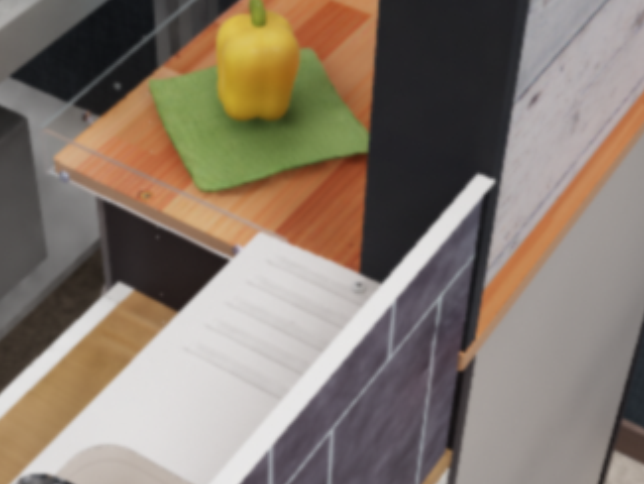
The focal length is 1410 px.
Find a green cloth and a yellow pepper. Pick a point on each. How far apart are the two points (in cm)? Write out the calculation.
Green cloth: at (312, 127), depth: about 81.4 cm
Yellow pepper: at (256, 74), depth: about 78.6 cm
Difference across the image: about 4.3 cm
Depth difference = 81.4 - 78.6 = 2.8 cm
Straight-line distance = sqrt(difference across the image^2 + depth difference^2) = sqrt(4.3^2 + 2.8^2) = 5.1 cm
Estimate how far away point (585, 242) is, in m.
0.82
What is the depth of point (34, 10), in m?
0.92
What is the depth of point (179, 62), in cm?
87.1
